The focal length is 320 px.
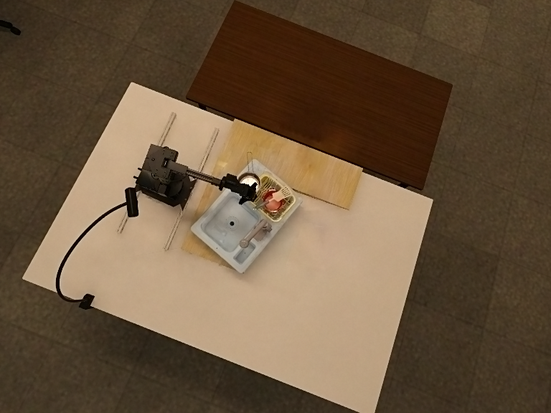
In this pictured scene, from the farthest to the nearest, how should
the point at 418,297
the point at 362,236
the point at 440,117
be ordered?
1. the point at 418,297
2. the point at 440,117
3. the point at 362,236

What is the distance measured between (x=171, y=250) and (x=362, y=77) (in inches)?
48.48

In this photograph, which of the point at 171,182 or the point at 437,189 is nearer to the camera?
the point at 171,182

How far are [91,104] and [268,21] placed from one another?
4.594 ft

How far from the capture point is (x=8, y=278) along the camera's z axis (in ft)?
6.339

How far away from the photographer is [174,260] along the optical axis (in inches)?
51.78

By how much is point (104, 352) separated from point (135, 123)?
138.5 cm

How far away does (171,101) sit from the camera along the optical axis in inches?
57.50

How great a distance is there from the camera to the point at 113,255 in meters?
1.302

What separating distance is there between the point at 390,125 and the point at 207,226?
99.3cm

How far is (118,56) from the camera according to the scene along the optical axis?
90.23 inches

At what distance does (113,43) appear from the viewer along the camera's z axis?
7.581 feet

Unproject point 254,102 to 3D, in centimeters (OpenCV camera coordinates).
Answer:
(-10.1, -49.5, 151.0)

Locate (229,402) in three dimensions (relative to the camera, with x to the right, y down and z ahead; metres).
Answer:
(-0.271, 1.168, 1.881)

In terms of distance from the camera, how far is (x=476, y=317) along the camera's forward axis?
2091mm

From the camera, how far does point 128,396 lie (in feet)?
6.066

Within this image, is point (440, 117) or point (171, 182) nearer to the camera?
point (171, 182)
